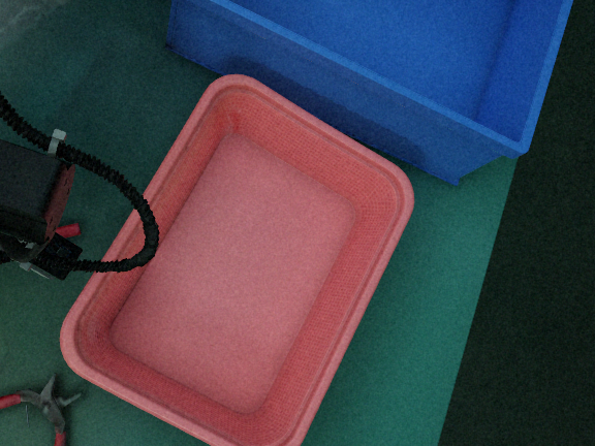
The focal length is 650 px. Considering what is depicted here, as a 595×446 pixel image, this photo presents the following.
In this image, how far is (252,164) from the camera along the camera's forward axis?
0.638 meters

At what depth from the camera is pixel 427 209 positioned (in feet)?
2.249

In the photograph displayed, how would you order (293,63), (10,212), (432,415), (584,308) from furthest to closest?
1. (584,308)
2. (432,415)
3. (293,63)
4. (10,212)

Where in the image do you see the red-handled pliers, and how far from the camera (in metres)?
(49, 408), 0.548 metres

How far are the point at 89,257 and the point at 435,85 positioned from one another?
402mm

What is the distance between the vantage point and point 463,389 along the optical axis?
4.620 ft

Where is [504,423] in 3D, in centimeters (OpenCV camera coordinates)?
(44.7, 43.4, 141.7)

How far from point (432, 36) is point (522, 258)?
0.914m

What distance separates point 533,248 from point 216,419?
45.43 inches

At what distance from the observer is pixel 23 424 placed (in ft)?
1.802

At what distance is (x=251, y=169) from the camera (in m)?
0.636

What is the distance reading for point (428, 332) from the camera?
25.96 inches

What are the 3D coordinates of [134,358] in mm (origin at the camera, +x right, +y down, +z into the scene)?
(-145, 121, 575)

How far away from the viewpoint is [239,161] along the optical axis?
0.635m

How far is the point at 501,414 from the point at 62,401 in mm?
1110

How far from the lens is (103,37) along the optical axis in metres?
0.632

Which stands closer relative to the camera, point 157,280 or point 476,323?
point 157,280

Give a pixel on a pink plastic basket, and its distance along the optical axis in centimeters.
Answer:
[269, 335], 61.0 centimeters

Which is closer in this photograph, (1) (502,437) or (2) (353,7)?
(2) (353,7)
